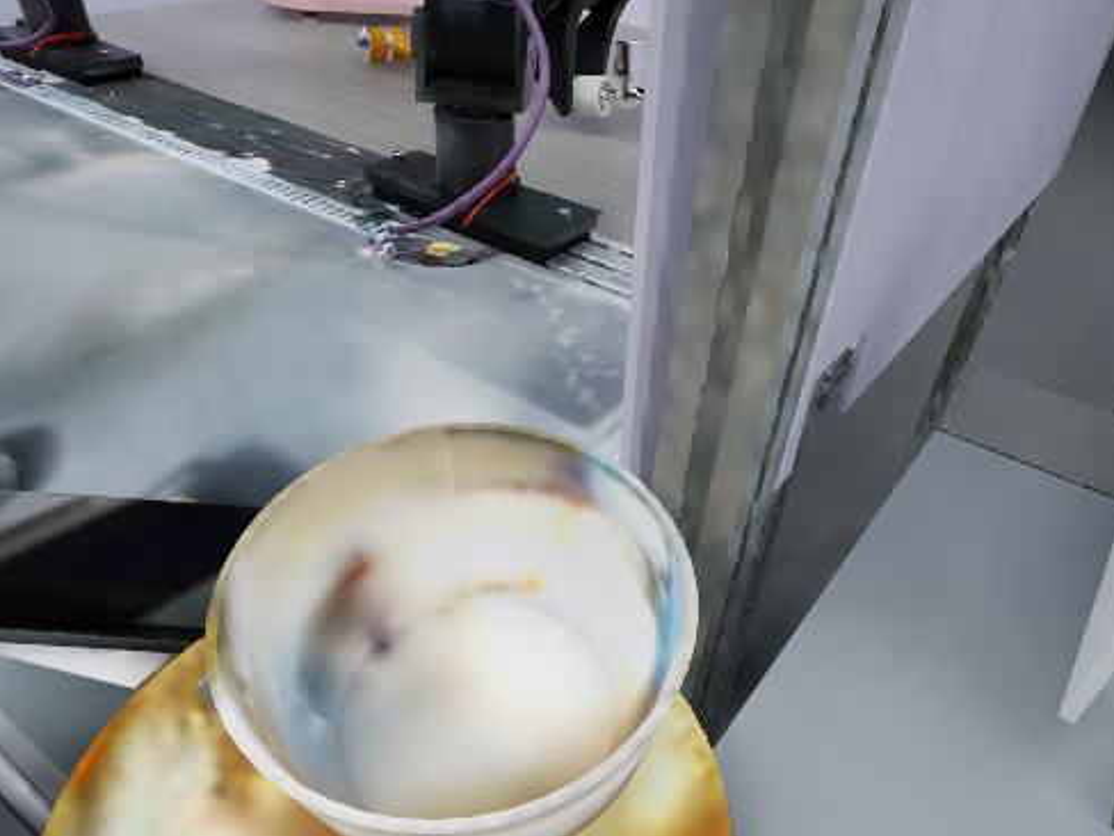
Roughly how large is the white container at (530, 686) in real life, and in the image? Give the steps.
Real span ≈ 13.2 cm
Opposite edges: (317, 816), (591, 450)
Apparent span = √((591 − 317)² + (816 − 450)²) = 457 px
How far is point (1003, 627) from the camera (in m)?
0.366
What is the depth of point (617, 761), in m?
0.193
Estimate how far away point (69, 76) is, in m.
0.880
